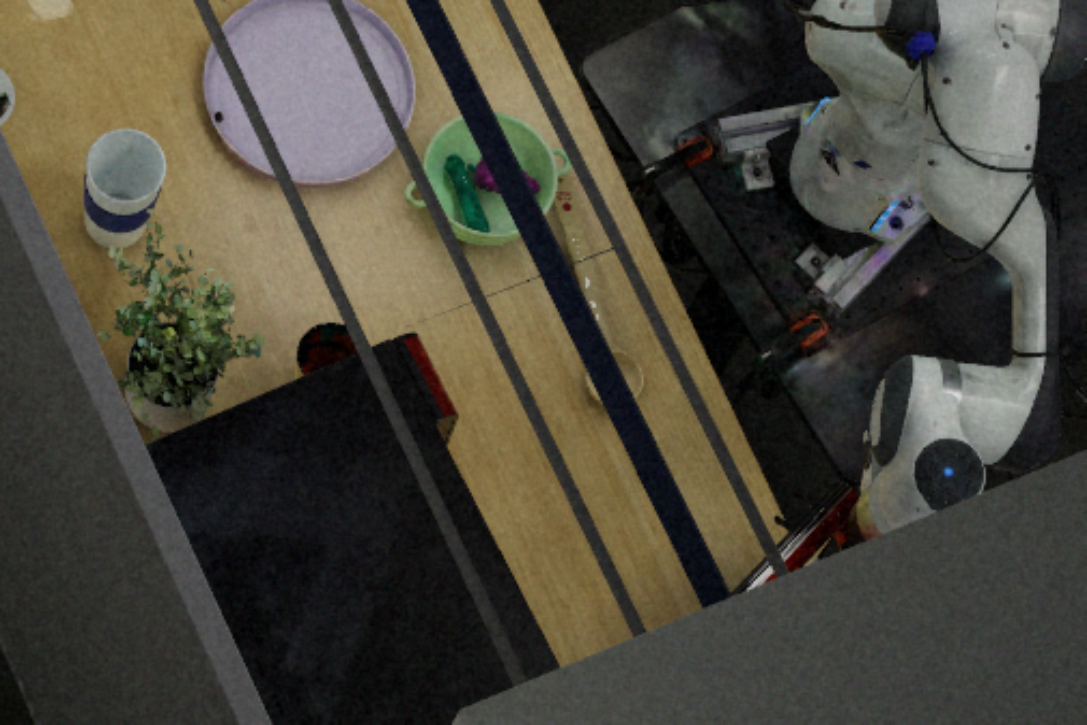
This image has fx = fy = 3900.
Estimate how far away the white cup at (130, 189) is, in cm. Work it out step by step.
Actual span ≈ 8.8 cm
Edge pixels: (83, 189), (160, 189)
Span in pixels = 160 − 83 = 77 px
Distance from the camera = focal length × actual span / span in pixels = 3900 × 8.8 / 77 = 445.7 cm
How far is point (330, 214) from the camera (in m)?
4.44
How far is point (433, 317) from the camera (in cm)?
440.2
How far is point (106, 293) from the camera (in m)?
4.37
